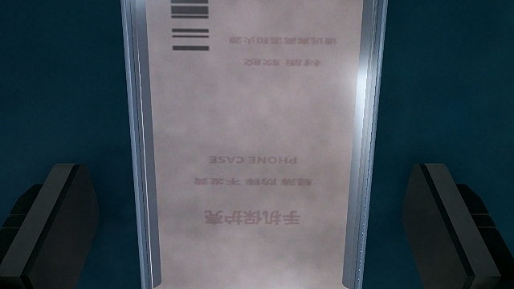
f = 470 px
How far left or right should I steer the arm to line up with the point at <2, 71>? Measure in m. 0.071 meters left to line up with the point at <2, 71>.
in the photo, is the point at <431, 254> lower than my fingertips Yes.
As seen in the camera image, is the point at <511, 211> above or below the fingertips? The point at <511, 211> appears below the fingertips in the camera image.
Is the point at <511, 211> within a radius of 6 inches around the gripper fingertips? Yes.
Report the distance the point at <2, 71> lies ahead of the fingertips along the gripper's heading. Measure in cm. Still 1.9 centimeters.
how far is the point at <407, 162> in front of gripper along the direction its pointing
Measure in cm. 1.0 centimeters along the approach axis.
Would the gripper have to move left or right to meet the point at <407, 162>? Right, that's it.
